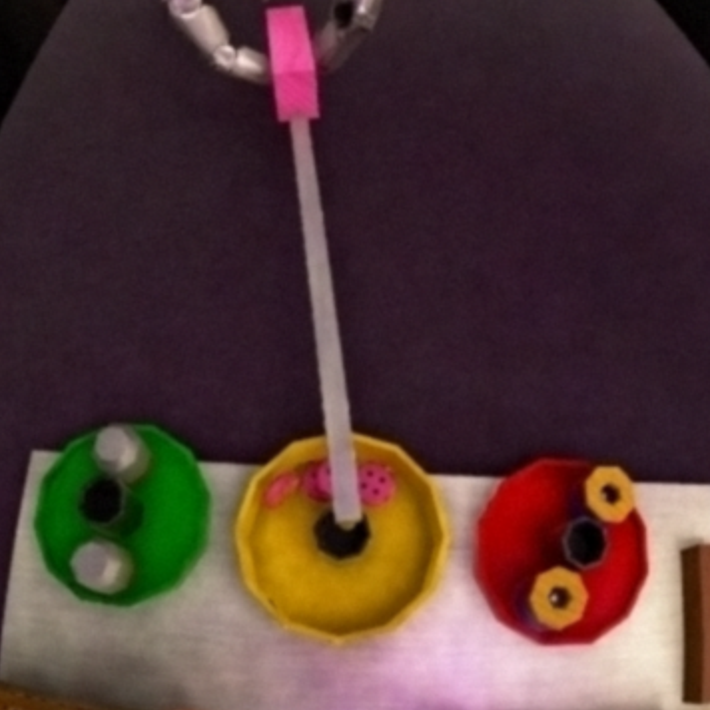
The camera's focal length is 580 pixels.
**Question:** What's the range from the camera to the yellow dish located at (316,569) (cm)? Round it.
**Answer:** 20

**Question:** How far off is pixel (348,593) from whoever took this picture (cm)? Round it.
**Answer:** 20

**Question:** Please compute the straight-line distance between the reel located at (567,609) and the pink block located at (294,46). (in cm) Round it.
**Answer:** 25

